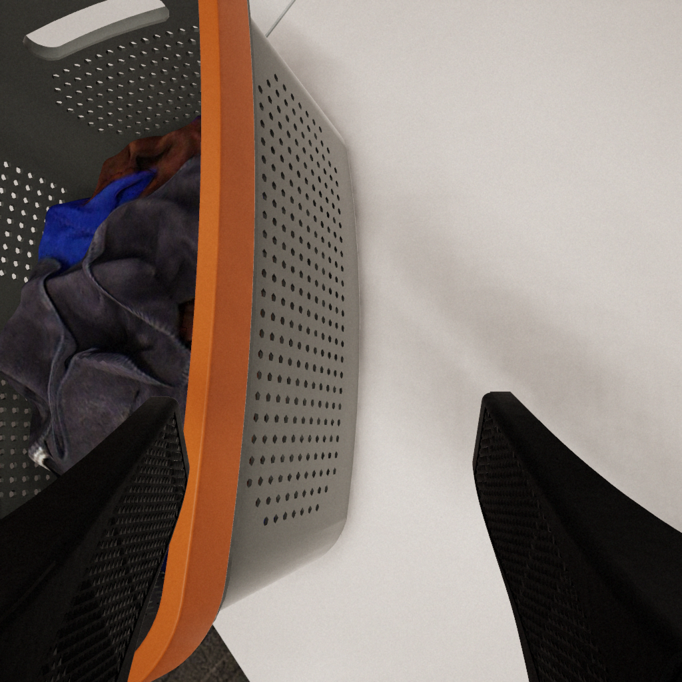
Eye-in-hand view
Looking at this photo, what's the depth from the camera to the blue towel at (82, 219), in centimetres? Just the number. 41.0
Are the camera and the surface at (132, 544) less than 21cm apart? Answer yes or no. Yes.
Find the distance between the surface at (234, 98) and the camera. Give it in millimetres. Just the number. 250
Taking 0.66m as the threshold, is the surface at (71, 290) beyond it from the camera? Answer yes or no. No.
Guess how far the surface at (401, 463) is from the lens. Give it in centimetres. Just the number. 38.3
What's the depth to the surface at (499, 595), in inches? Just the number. 13.6
